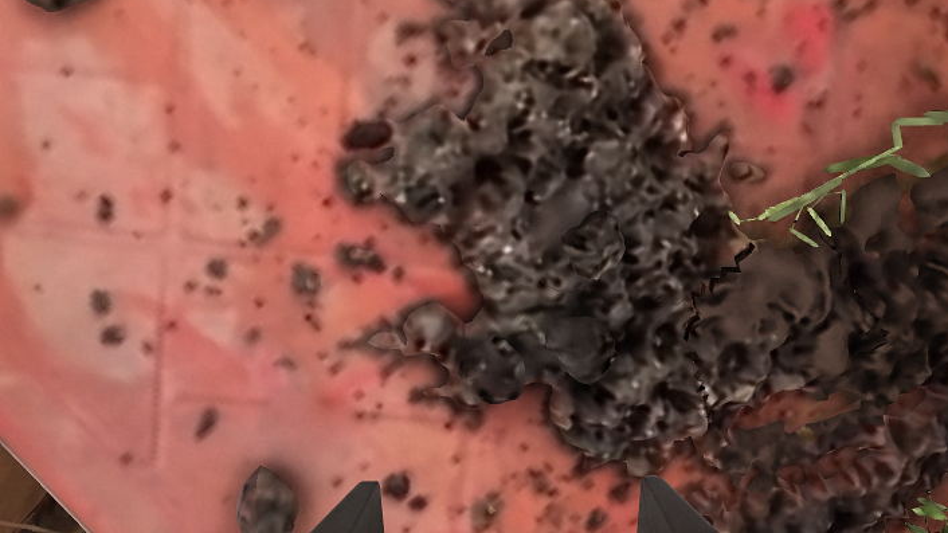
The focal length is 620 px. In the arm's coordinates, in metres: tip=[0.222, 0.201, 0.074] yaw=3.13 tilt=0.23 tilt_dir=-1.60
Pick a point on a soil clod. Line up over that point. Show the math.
Soil clod: pixel (274, 500)
Going straight down, the gripper lands at: (508, 350)
Error right in the image ≈ -0.069 m
Error up in the image ≈ -0.045 m
Image right, in the arm's axes = (cos(yaw), sin(yaw)) = (cos(3.13), sin(3.13)) = (-1.000, 0.012)
Image up, in the arm's axes = (-sin(yaw), cos(yaw)) = (-0.012, -1.000)
Move = error right × image right + error up × image up = -0.069 × (-1.000, 0.012) + (-0.045) × (-0.012, -1.000) = (0.070, 0.044) m
Target = tip + move = (0.222, 0.201) + (0.070, 0.044) = (0.292, 0.245) m
Length of the move = √(0.070² + 0.044²) = 0.083 m
Lined up to begin with (within 0.02 m)? 0.083 ≥ 0.02, so no
